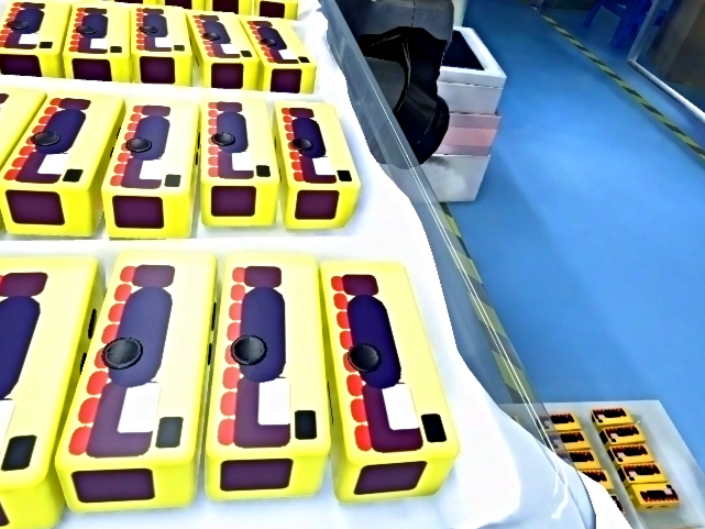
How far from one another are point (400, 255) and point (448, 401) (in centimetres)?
5.1

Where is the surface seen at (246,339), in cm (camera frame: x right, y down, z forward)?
(-2.5, 1.7, 13.7)

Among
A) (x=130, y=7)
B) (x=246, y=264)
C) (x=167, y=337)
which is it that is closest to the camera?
(x=167, y=337)

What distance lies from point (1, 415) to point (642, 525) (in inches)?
31.64

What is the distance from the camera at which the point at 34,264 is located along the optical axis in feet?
0.47

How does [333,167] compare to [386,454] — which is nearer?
[386,454]

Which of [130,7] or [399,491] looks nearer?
[399,491]

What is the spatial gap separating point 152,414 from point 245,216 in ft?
0.28

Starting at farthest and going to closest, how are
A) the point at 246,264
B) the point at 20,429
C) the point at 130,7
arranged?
1. the point at 130,7
2. the point at 246,264
3. the point at 20,429

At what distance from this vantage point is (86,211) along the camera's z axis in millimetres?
174

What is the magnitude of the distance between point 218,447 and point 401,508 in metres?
0.05

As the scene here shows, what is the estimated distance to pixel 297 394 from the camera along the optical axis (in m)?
0.13

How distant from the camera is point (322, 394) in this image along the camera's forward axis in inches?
5.13

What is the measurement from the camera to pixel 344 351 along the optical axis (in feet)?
0.46

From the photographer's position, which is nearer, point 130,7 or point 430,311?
point 430,311

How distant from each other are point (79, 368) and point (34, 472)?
28 millimetres

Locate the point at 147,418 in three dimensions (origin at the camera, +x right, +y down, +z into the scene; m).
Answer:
(-0.042, 0.031, 0.120)

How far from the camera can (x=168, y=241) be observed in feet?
0.52

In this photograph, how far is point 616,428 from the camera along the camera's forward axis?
0.82 meters

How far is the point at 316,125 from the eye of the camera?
0.710 ft

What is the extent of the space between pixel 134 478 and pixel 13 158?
112 millimetres

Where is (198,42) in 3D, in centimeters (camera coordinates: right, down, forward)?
(-7.3, -10.5, 25.6)

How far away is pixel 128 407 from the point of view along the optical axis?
0.396 ft
